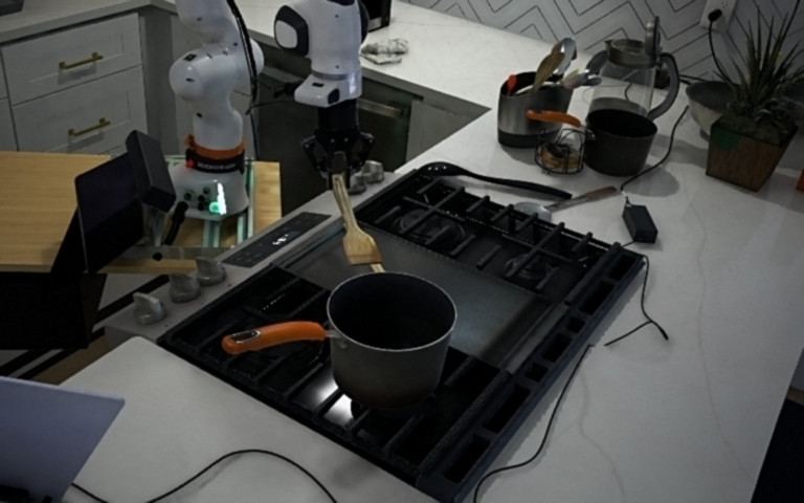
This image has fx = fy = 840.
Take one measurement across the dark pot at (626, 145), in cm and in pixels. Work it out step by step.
True size ≈ 14.9 cm
Edge pixels: (592, 111), (592, 169)
Size in pixels = 169 - 111 = 58 px
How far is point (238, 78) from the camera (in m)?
1.84
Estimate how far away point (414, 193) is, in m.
1.88
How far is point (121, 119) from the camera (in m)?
2.98
